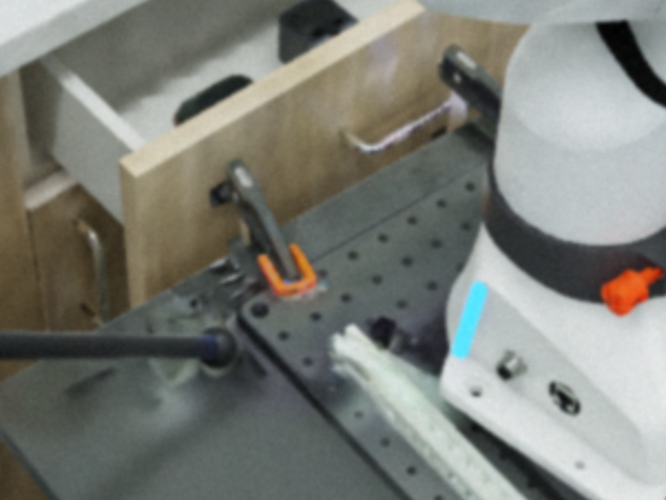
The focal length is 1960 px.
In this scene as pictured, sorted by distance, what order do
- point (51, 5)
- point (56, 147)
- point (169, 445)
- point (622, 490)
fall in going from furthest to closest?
point (56, 147)
point (51, 5)
point (169, 445)
point (622, 490)

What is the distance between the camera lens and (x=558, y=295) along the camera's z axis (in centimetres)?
109.2

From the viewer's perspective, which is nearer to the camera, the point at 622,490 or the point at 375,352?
the point at 622,490

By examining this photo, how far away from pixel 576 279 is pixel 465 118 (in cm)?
33.0

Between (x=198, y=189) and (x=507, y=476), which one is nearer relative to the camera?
(x=507, y=476)

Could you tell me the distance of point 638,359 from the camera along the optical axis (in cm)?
108.8

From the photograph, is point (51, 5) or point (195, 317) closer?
point (195, 317)

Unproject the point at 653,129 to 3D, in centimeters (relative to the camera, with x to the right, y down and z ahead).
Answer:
(16.3, -6.1, 99.8)

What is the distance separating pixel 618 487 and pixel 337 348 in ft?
0.644

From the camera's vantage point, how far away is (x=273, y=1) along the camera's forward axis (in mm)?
1534

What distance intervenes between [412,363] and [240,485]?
0.135 metres

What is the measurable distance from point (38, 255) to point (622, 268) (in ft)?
1.801

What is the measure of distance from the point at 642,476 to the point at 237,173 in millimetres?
344

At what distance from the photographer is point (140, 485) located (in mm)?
1176

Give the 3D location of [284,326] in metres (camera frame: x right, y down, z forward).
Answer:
(-0.031, 0.048, 1.241)

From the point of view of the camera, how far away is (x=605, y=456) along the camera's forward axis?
3.712 feet

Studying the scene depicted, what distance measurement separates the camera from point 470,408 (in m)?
1.158

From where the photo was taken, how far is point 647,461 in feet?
3.627

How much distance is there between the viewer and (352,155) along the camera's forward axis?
140.8 centimetres

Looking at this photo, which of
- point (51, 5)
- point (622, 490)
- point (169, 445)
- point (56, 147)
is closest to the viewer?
point (622, 490)

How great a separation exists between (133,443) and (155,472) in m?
0.025

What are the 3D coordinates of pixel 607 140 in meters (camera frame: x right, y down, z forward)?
(0.141, -0.056, 1.005)

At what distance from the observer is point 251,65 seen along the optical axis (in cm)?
148.7
